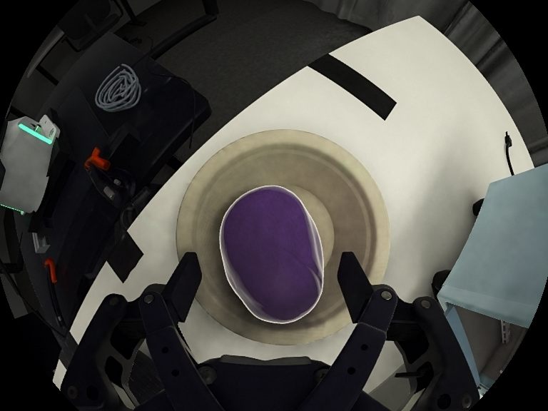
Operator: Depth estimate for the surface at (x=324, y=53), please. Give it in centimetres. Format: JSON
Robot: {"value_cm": 116}
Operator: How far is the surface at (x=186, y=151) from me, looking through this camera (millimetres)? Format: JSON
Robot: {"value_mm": 1014}
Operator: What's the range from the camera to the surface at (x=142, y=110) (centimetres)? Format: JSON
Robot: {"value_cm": 23}
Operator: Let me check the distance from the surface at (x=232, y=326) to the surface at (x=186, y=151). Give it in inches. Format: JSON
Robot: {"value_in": 43}
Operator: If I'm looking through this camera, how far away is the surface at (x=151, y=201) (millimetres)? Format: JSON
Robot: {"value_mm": 164}
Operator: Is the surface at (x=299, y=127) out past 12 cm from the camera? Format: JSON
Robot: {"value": true}
